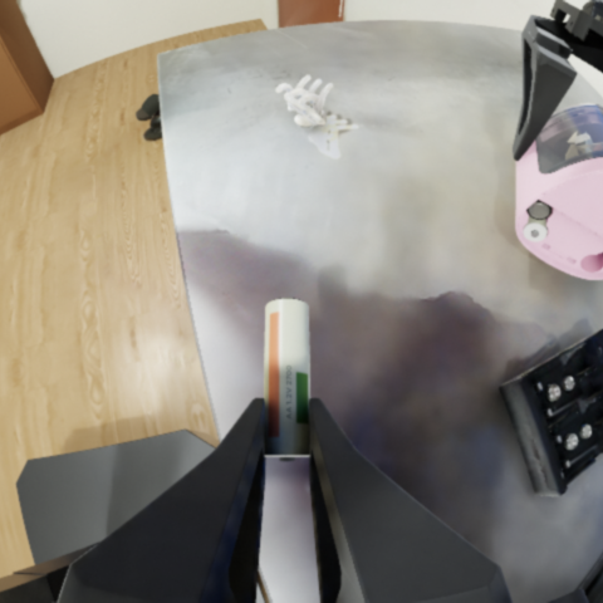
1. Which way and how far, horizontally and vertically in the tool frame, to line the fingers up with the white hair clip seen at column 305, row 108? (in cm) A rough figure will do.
right: 1, up: 9
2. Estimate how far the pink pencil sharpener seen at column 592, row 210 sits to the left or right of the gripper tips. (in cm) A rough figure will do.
right: 15
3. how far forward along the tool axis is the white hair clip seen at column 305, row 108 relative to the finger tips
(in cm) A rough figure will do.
16
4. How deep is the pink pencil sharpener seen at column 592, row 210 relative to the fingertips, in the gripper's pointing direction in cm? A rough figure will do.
6
